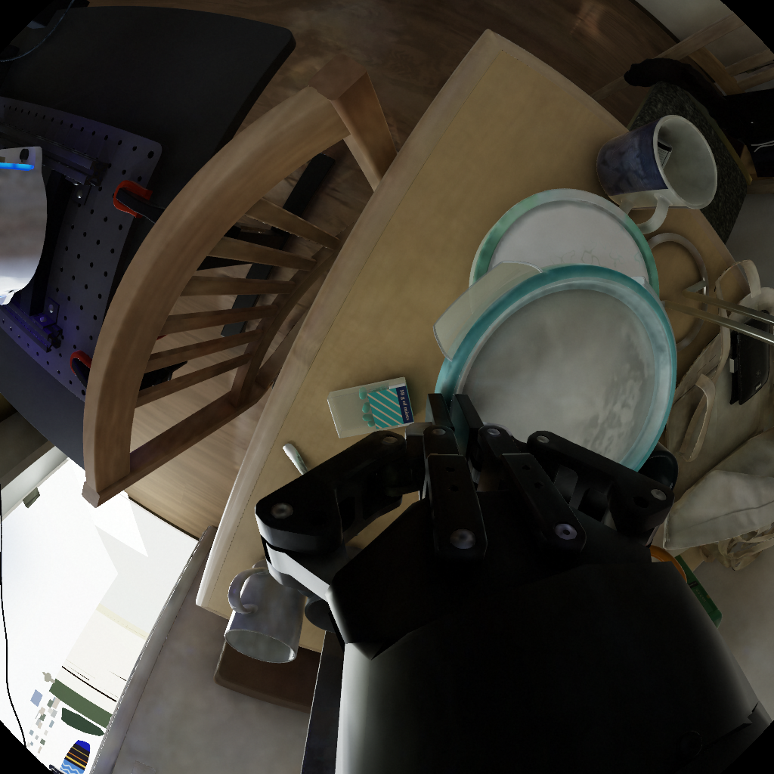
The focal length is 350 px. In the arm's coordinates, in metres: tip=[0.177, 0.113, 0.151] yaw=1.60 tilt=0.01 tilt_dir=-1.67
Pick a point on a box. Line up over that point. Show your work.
Box: at (355, 412)
Where the gripper would land: (419, 340)
Gap right in the image ~ -0.056 m
Gap up in the image ~ -0.064 m
Image right, in the arm's axes = (cos(yaw), sin(yaw)) = (cos(1.60), sin(1.60)) = (-0.029, 1.000)
Image up, in the arm's axes = (-sin(yaw), cos(yaw)) = (-1.000, -0.029)
Move = gap right * image right + gap up * image up = -0.056 * (-0.029, 1.000) + (-0.064) * (-1.000, -0.029) = (0.066, -0.054) m
Goal = tip + move = (0.177, 0.113) + (0.066, -0.054) = (0.243, 0.059) m
Distance to move = sqrt(0.066**2 + (-0.054)**2) = 0.085 m
Already lined up (within 0.02 m)? 0.085 >= 0.02, so no
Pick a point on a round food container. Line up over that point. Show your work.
Round food container: at (497, 233)
Where the gripper would land: (419, 340)
Gap right in the image ~ 0.041 m
Gap up in the image ~ 0.094 m
Image right, in the arm's axes = (cos(yaw), sin(yaw)) = (cos(1.60), sin(1.60)) = (-0.029, 1.000)
Image up, in the arm's axes = (-sin(yaw), cos(yaw)) = (-1.000, -0.029)
Move = gap right * image right + gap up * image up = 0.041 * (-0.029, 1.000) + 0.094 * (-1.000, -0.029) = (-0.095, 0.038) m
Goal = tip + move = (0.177, 0.113) + (-0.095, 0.038) = (0.082, 0.151) m
Distance to move = sqrt((-0.095)**2 + 0.038**2) = 0.102 m
Already lined up (within 0.02 m)? 0.102 >= 0.02, so no
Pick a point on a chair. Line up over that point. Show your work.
Chair: at (123, 351)
Where the gripper would land: (419, 340)
Gap right in the image ~ -0.246 m
Gap up in the image ~ 0.010 m (measured in the arm's xy plane; from this camera angle, the point appears below the landing spot)
Image right, in the arm's axes = (cos(yaw), sin(yaw)) = (cos(1.60), sin(1.60)) = (-0.029, 1.000)
Image up, in the arm's axes = (-sin(yaw), cos(yaw)) = (-1.000, -0.029)
Move = gap right * image right + gap up * image up = -0.246 * (-0.029, 1.000) + 0.010 * (-1.000, -0.029) = (-0.003, -0.246) m
Goal = tip + move = (0.177, 0.113) + (-0.003, -0.246) = (0.174, -0.133) m
Distance to move = sqrt((-0.003)**2 + (-0.246)**2) = 0.246 m
Already lined up (within 0.02 m)? 0.246 >= 0.02, so no
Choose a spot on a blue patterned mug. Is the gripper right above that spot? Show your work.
Blue patterned mug: at (695, 167)
Where the gripper would land: (419, 340)
Gap right in the image ~ 0.230 m
Gap up in the image ~ 0.191 m
Image right, in the arm's axes = (cos(yaw), sin(yaw)) = (cos(1.60), sin(1.60)) = (-0.029, 1.000)
Image up, in the arm's axes = (-sin(yaw), cos(yaw)) = (-1.000, -0.029)
Move = gap right * image right + gap up * image up = 0.230 * (-0.029, 1.000) + 0.191 * (-1.000, -0.029) = (-0.198, 0.224) m
Goal = tip + move = (0.177, 0.113) + (-0.198, 0.224) = (-0.021, 0.337) m
Distance to move = sqrt((-0.198)**2 + 0.224**2) = 0.299 m
Lined up (within 0.02 m)? 0.299 >= 0.02, so no
